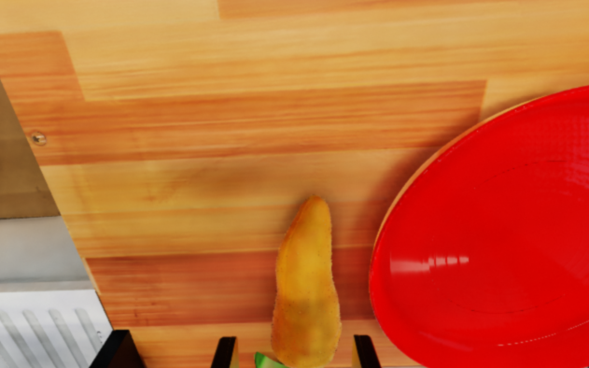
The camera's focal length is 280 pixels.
- Tell me if the surface at (124, 247) is farther away than the carrot located at (299, 287). Return a boolean.
- true
- Distance from camera to the surface at (316, 337): does it exceed 6.4 centimetres? Return a boolean.
- true
- camera to the surface at (97, 73) distance pls
In cm, please. Round it. Say it as you would aloud.
- thirteen centimetres
- I'd like the distance from the camera to the surface at (557, 279). In cm, please. Round it. Say it as you would aloud.
- seventeen centimetres
- I'd like the distance from the camera to the surface at (107, 10). In cm, please. Round it. Say it as you would aloud.
- twelve centimetres
- Which is nearer in depth, the surface at (49, 57) or the surface at (26, 353)?
- the surface at (49, 57)
- How far would I have to move to get from the carrot located at (299, 287) to the surface at (97, 73) in a straight line, in cm? Round it. Say it as you would aloud.
- fourteen centimetres
